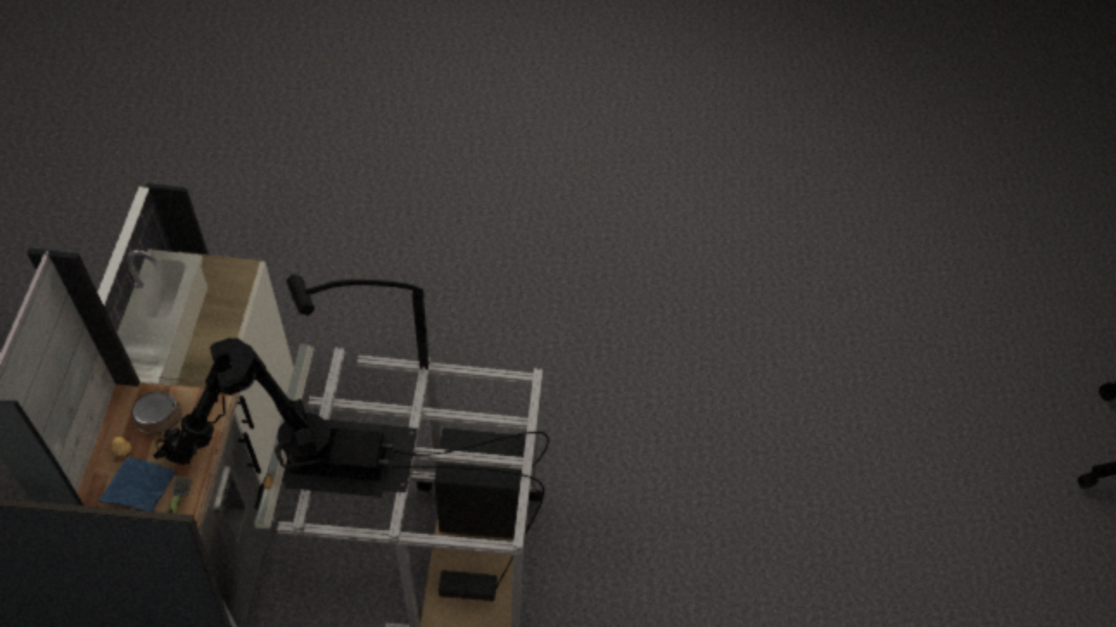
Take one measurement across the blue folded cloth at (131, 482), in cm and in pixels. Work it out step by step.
Physical span ≈ 10.8 cm
Opposite edges: (115, 473), (159, 499)
Span in the image = √((159 - 115)² + (499 - 473)²) = 51 px
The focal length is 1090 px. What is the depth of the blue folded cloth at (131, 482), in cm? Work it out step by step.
Depth = focal length · physical span / span in the image = 1090 · 10.8 / 51 = 230.8 cm
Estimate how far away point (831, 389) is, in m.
3.344
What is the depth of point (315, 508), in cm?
291.2
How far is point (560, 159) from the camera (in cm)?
369.5
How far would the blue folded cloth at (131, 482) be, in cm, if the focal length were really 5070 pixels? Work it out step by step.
Depth = focal length · physical span / span in the image = 5070 · 10.8 / 51 = 1073.6 cm
